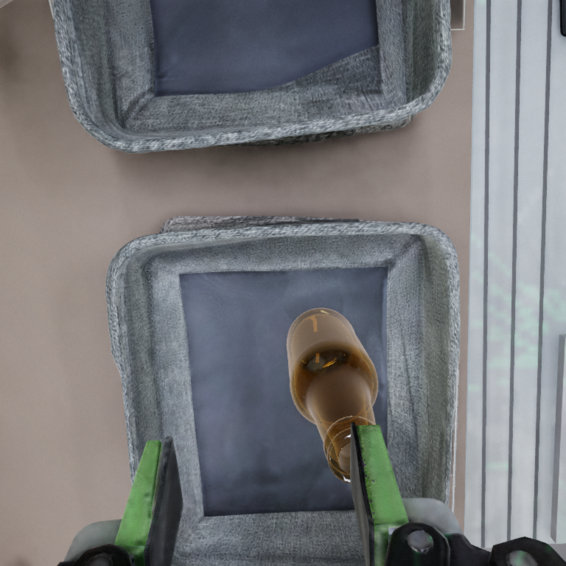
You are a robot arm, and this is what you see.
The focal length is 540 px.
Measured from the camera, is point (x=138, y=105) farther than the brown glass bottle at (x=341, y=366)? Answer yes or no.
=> Yes
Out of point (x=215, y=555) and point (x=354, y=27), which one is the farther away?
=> Point (x=215, y=555)
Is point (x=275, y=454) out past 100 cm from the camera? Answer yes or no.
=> No
